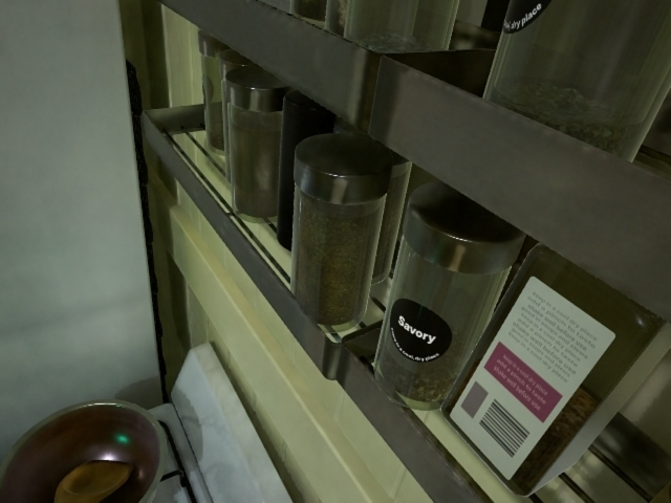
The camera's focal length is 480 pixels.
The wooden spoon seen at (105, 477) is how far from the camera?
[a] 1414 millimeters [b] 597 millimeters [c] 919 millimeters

[b]

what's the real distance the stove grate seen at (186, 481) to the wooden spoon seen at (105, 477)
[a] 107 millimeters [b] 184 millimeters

[a]

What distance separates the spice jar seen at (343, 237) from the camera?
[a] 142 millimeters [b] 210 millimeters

[b]

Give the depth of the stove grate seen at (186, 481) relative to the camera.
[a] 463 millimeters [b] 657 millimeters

[b]

